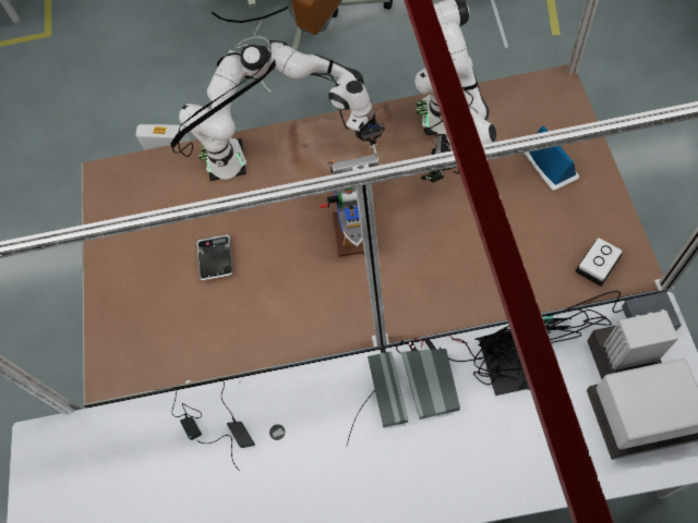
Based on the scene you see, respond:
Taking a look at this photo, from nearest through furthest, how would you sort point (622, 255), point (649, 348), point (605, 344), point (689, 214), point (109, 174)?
point (649, 348) → point (605, 344) → point (622, 255) → point (109, 174) → point (689, 214)

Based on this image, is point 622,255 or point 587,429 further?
point 622,255

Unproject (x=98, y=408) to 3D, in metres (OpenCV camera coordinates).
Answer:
(-1.000, 0.586, 2.862)

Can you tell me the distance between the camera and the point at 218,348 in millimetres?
2933

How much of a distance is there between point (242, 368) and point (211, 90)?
1.163 metres

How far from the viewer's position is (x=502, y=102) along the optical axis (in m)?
3.385

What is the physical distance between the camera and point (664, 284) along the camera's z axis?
9.363 ft

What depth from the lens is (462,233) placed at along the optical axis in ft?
10.114

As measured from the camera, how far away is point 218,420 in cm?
279.9

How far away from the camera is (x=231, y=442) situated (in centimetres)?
274.9

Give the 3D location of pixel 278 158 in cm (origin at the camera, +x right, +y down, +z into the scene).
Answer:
(-32.8, -48.1, 334.3)

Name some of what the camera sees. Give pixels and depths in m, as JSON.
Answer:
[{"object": "black white block", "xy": [596, 260], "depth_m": 2.905}, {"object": "blue block", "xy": [555, 169], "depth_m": 3.104}]

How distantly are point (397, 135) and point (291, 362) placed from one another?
3.905 ft

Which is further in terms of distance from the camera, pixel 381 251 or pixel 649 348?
pixel 381 251

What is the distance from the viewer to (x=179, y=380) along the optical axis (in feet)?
9.456

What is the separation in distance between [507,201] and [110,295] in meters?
1.771

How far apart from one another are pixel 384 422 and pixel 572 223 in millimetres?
1179

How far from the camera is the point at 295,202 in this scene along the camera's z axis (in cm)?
322.6
